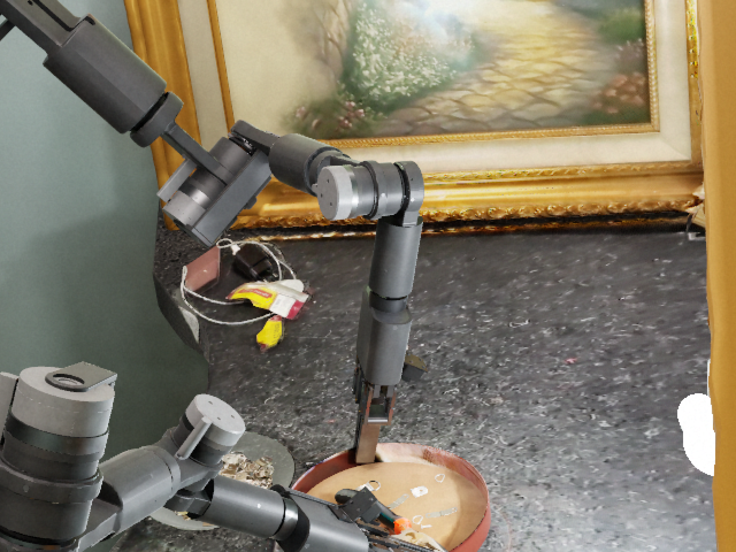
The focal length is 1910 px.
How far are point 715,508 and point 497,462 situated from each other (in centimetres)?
143.6

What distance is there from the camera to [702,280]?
2.52 meters

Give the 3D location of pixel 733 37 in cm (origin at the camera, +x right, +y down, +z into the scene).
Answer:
(21.2, -13.9, 110.9)

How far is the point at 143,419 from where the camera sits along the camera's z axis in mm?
3101

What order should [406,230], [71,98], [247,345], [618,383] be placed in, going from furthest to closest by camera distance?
[71,98] > [247,345] > [618,383] > [406,230]

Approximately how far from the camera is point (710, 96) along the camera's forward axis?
1.06 meters

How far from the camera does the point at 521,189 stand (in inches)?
103.52

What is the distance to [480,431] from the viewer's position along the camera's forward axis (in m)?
2.27

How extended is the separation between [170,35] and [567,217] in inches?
23.87

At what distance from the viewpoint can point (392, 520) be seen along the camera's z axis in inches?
82.16

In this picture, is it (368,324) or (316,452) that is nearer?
(368,324)

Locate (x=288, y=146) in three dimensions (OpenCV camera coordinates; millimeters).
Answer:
(-90, -145, 2147)

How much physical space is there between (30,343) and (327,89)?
2.423 ft

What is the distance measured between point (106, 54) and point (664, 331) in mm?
785

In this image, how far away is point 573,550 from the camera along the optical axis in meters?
2.08

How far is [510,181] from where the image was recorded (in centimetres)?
263.2

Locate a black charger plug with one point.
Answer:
[255, 269]

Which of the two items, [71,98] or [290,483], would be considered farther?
[71,98]
